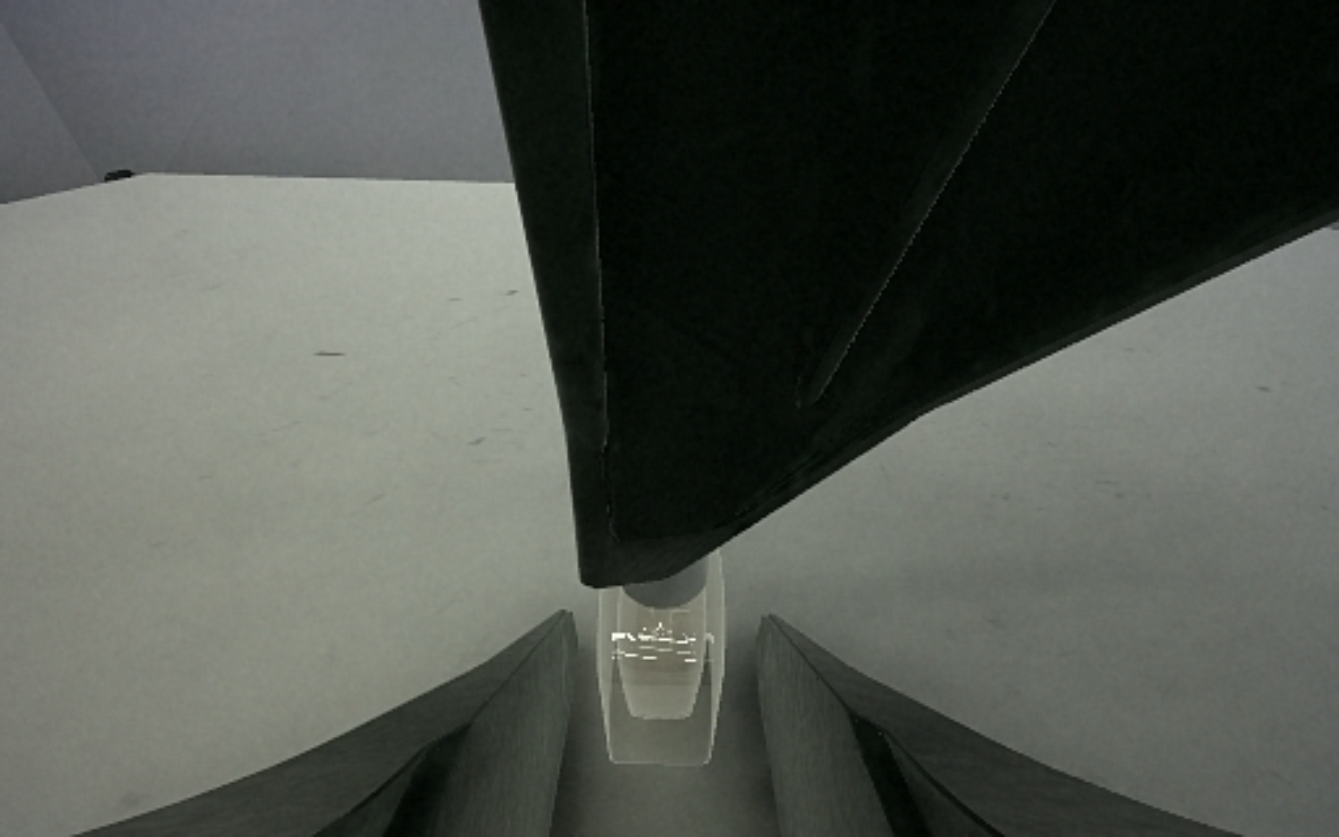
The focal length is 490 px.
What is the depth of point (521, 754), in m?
0.067
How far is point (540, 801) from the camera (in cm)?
7.6
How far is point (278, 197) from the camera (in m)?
0.434
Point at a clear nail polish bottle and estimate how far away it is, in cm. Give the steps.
Position in the image: (665, 707)
Edges: (599, 656), (724, 656)
Size in the image = 724 - 599 = 125 px
True size ~ 1.9 cm
Distance from the camera = focal length * true size / size in the image = 490 * 1.9 / 125 = 7.4 cm
